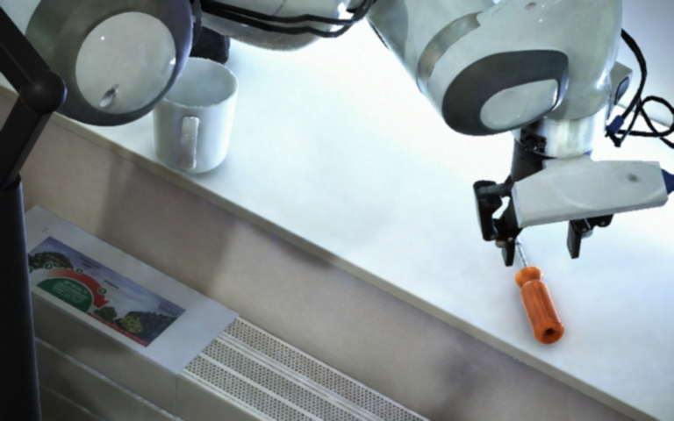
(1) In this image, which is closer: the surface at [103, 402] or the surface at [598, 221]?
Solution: surface at [598, 221]
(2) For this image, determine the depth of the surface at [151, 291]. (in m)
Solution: 1.73
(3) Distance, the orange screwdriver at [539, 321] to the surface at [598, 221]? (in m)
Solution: 0.12
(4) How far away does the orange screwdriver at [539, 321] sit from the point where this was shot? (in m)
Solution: 1.48
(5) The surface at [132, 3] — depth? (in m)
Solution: 0.92
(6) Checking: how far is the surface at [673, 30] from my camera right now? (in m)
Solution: 1.65
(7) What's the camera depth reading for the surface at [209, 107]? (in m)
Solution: 1.56
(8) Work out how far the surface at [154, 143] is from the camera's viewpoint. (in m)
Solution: 1.63
